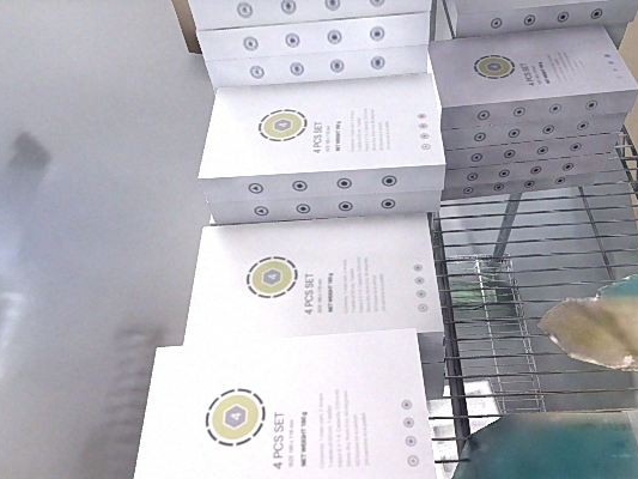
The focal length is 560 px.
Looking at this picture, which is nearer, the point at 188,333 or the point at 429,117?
the point at 188,333

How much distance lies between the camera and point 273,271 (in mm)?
449

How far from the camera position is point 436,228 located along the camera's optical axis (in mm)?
643

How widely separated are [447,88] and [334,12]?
6.51 inches

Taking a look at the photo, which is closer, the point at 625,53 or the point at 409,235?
the point at 409,235

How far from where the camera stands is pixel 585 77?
55.0 cm

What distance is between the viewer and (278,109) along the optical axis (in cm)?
48.1

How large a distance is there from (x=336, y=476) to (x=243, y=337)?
0.121 meters

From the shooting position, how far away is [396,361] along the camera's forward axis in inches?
15.35

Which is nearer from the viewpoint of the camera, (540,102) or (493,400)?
(540,102)

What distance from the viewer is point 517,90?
21.63 inches

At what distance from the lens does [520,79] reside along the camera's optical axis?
559 mm

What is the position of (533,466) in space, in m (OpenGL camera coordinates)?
(0.183, -0.193, -0.472)

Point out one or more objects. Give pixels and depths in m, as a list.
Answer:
- wire rack [461,423]: 0.506 m
- white printed box [225,211]: 0.472 m

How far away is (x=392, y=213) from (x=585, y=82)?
25.5 centimetres

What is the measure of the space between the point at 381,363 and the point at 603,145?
0.380m

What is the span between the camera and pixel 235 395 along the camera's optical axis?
15.30 inches

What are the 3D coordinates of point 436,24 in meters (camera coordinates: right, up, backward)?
(0.152, 0.279, -0.721)
